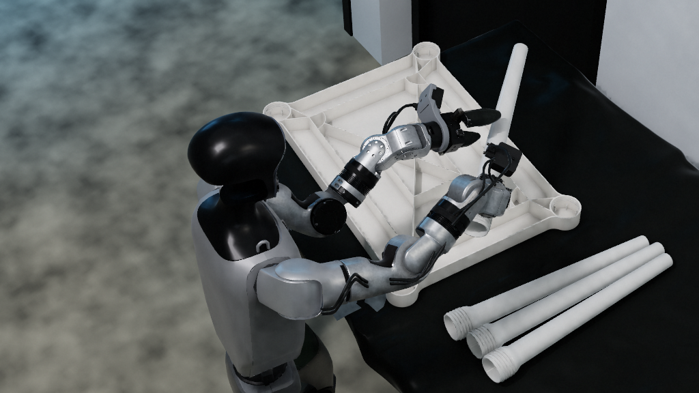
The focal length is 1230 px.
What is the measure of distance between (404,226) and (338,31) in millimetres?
1635

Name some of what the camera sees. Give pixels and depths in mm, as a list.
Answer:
- white table leg (514, 354): 2091 mm

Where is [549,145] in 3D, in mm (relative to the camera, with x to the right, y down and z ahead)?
(401, -102, 2473)

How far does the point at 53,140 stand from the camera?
361.8cm

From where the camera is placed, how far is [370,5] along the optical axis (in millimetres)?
3640

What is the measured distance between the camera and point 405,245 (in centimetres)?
187.9

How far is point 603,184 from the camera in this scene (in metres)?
2.39

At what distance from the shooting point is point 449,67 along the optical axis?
2.64 meters

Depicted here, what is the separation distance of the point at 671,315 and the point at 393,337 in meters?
0.49

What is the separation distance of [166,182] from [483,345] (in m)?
1.59

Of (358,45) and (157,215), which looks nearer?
(157,215)

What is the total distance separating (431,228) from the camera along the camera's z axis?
1.89 m

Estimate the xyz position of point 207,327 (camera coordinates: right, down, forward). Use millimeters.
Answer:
(-361, 335, 3139)

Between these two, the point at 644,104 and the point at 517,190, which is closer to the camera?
the point at 517,190

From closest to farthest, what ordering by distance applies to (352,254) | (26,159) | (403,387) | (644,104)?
(403,387), (352,254), (644,104), (26,159)

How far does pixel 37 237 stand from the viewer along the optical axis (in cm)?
337.2

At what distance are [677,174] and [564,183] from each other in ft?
0.71

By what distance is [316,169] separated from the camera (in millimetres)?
2462
